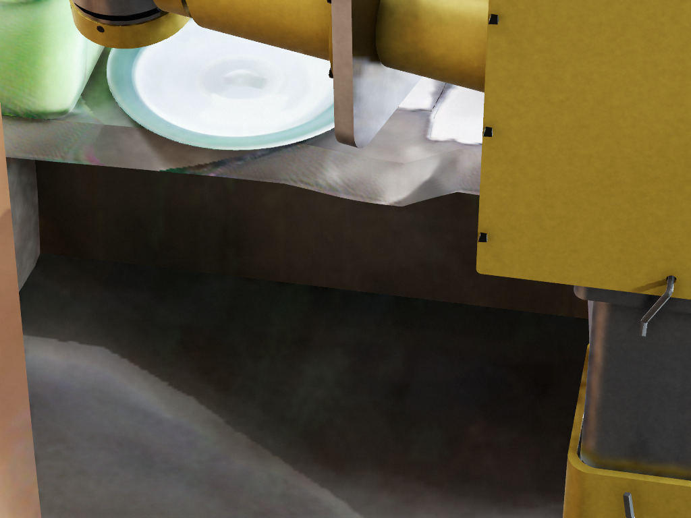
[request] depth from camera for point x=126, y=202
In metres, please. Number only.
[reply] 3.29
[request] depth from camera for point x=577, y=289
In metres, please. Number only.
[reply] 1.87
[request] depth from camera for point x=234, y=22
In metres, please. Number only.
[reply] 1.88
